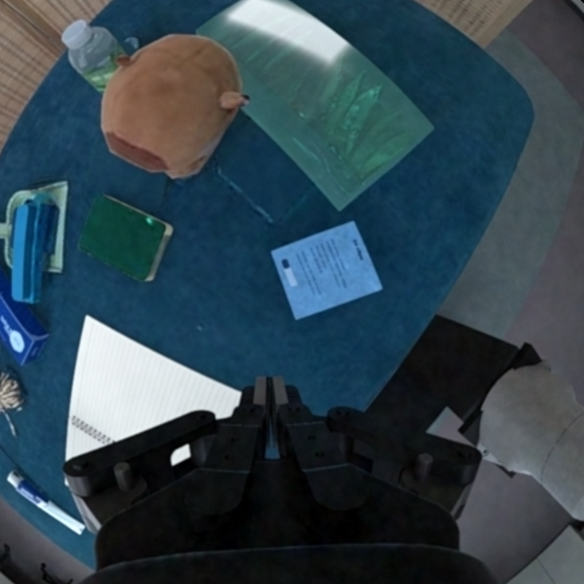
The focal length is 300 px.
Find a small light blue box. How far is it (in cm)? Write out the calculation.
Position in the image: (331, 270)
Opposite edges: (283, 285), (368, 254)
Size in the image = √((368 − 283)² + (285 − 254)²) = 90 px
Actual size ≈ 8.9 cm
Depth = focal length × actual size / size in the image = 300 × 8.9 / 90 = 29.7 cm
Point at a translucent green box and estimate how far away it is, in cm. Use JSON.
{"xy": [295, 98], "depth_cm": 22.2}
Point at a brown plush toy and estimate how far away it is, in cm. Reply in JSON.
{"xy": [184, 89], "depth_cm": 17.7}
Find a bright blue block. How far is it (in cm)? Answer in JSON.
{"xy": [21, 282], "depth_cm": 29.6}
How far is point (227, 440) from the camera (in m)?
0.079
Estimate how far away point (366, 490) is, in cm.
5.3
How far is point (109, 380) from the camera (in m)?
0.368
